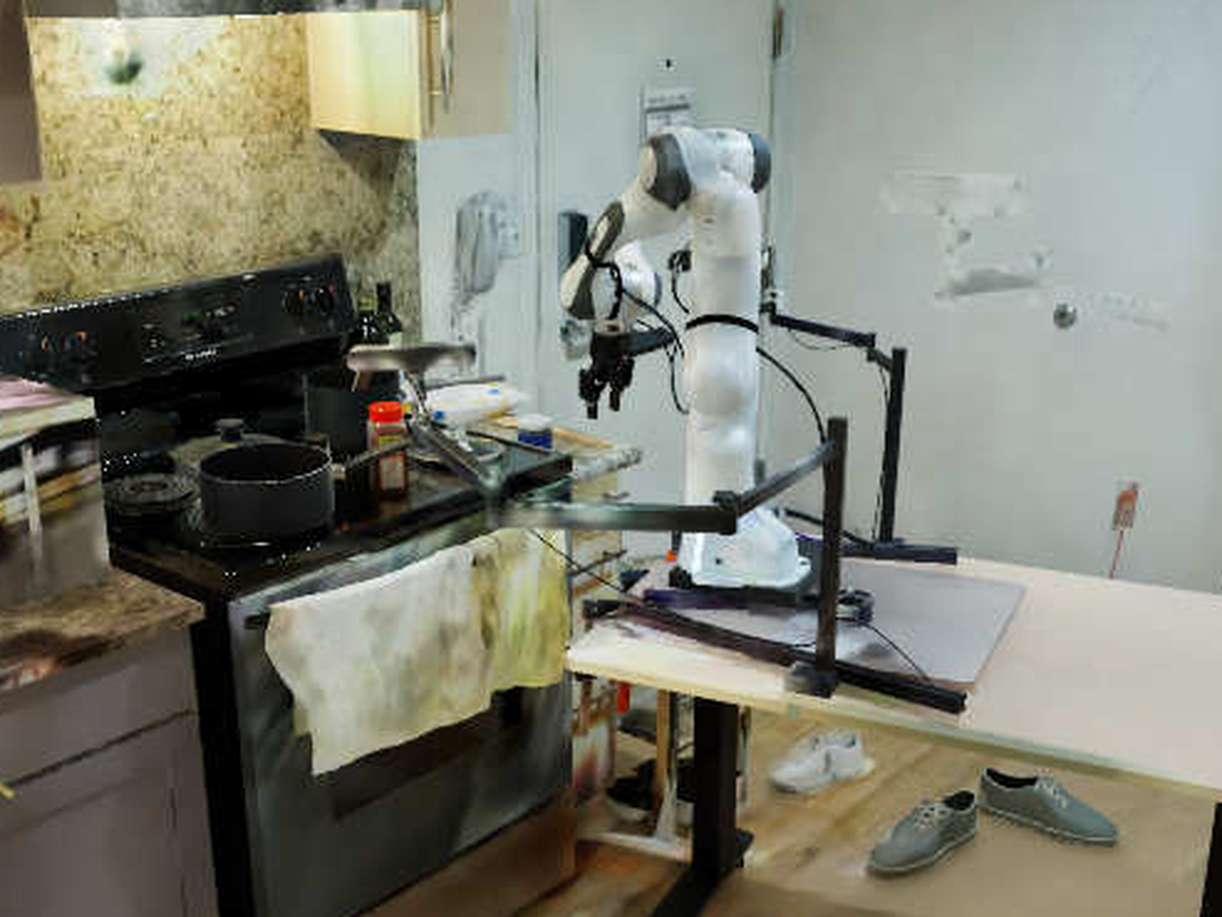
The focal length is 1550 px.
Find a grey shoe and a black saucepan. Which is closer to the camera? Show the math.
Grey shoe: at (913, 856), depth: about 314.4 cm
Black saucepan: at (239, 491), depth: about 232.4 cm
Comparison: 232.4 < 314.4
Closer: black saucepan
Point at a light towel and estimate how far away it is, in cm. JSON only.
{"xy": [395, 645], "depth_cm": 245.2}
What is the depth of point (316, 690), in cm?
236.8
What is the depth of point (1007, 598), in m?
2.579
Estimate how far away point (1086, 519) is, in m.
4.051
